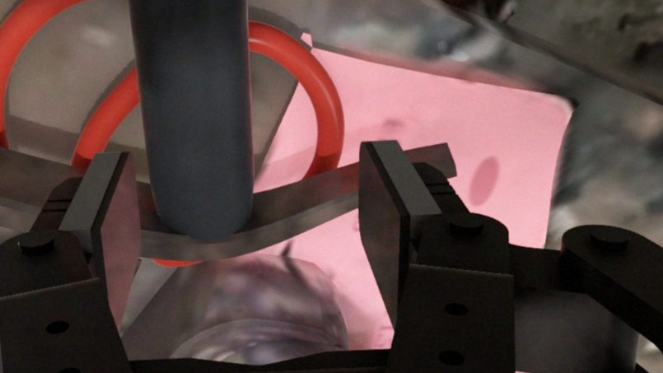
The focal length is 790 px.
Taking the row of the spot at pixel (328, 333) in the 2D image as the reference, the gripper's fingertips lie above it.
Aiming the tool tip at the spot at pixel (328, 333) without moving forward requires 0.029 m to the right and 0.088 m down.
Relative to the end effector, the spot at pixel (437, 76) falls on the right.
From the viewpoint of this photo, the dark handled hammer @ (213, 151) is 0.217 m away.
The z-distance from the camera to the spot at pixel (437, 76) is 0.247 m.
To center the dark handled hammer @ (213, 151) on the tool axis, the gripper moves 0.008 m to the left and 0.013 m down.
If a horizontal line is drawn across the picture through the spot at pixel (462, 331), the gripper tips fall above it.
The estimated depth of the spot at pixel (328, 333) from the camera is 0.266 m.
